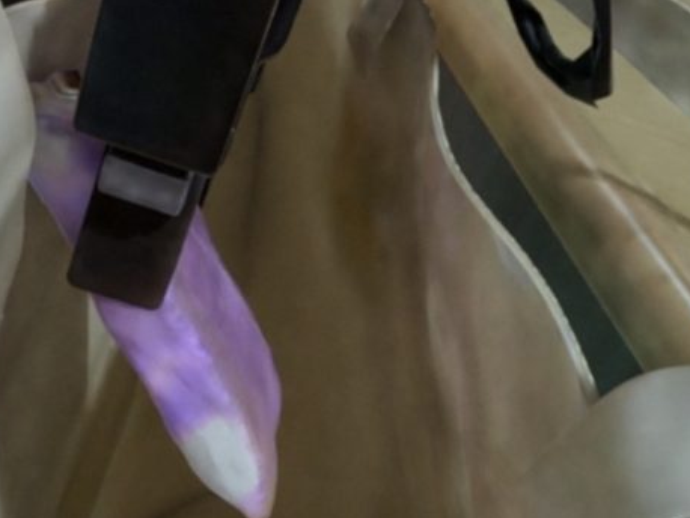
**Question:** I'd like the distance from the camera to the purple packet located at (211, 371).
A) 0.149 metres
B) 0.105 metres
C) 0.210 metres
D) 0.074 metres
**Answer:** C

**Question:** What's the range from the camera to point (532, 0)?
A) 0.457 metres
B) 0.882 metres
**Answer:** A

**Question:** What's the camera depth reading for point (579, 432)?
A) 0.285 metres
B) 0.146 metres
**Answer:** B

